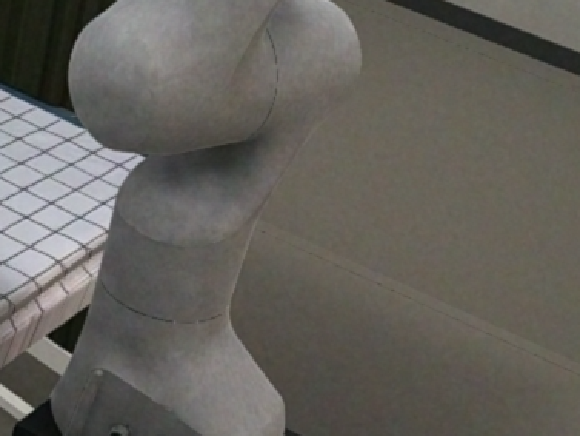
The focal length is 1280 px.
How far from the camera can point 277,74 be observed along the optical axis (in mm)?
918

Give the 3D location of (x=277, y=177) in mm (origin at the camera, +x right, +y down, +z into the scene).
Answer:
(-10, -31, 980)

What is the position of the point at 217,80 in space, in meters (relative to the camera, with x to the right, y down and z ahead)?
(-0.050, -0.093, 0.869)

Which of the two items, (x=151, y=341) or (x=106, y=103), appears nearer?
(x=106, y=103)

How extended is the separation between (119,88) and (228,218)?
164mm

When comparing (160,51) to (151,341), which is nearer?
(160,51)

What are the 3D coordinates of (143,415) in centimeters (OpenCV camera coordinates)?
(-11.7, 15.7, 101.3)

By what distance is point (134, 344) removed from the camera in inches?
39.48

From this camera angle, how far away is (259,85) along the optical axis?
2.967 feet

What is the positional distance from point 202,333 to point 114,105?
9.28 inches

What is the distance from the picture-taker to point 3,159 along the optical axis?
57.92 inches

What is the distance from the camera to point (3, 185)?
1.418m

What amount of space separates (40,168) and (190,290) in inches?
21.60

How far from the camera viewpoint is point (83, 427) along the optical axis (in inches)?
40.75

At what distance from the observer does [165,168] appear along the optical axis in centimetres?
99.0

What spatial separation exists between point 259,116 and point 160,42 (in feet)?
0.353

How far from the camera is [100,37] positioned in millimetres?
856

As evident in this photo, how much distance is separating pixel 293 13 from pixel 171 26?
12.8 centimetres

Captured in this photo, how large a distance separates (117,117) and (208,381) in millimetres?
258

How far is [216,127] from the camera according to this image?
893 millimetres
